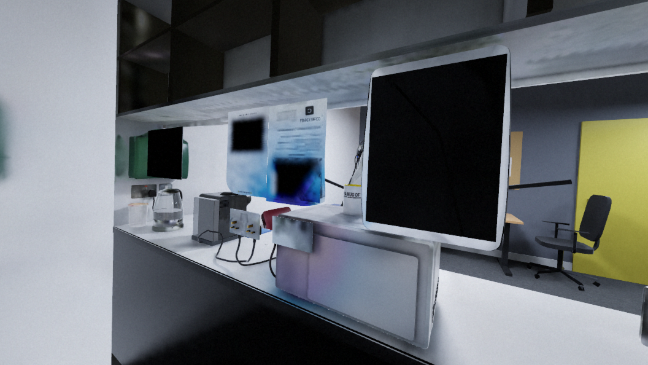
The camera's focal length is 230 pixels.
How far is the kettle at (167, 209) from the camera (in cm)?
134.3
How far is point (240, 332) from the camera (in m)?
0.790
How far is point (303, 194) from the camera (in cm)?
65.0
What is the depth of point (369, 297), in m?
0.555
